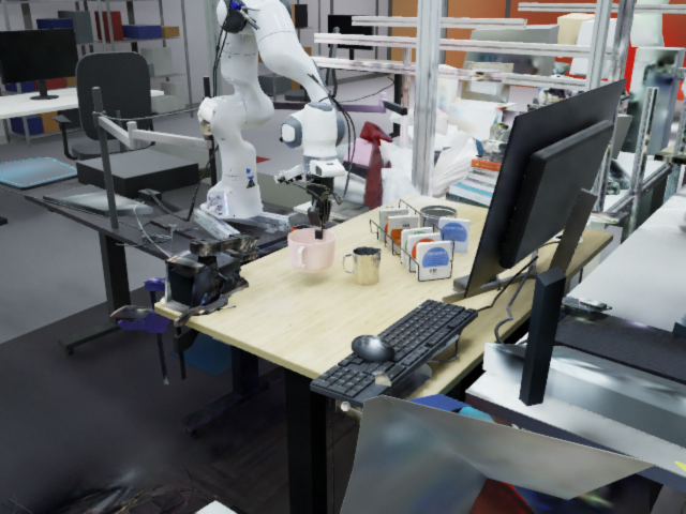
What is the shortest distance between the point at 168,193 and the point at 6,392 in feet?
3.315

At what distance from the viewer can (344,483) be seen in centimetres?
214.8

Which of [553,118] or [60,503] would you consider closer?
[553,118]

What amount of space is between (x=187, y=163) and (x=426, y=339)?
1.738 m

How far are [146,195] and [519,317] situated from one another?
1562 millimetres

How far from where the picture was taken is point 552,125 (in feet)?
4.932

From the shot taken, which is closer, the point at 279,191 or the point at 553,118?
the point at 553,118

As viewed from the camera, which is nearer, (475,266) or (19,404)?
(475,266)

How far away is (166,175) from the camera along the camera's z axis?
2.677 meters

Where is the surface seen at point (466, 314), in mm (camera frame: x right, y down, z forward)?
(265, 123, 1432)

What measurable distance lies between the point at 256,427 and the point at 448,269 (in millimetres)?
1049

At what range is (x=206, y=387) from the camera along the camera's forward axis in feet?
8.752

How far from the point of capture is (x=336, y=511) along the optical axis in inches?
80.06

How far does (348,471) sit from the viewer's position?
220.0cm

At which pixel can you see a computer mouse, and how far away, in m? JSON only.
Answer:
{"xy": [368, 349], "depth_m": 1.258}

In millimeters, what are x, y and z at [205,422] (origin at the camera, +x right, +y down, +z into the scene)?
(-484, 581, 2344)

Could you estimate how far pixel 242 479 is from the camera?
7.110 ft

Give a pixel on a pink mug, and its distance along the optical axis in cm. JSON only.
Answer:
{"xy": [317, 258], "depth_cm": 171.0}

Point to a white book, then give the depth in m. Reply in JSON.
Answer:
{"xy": [427, 253], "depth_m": 1.753}

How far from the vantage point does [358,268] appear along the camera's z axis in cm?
174.0

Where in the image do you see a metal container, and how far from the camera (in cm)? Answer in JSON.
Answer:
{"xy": [371, 271], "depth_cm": 174.0}

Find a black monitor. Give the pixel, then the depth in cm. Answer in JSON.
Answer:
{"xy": [539, 171], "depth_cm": 144.1}
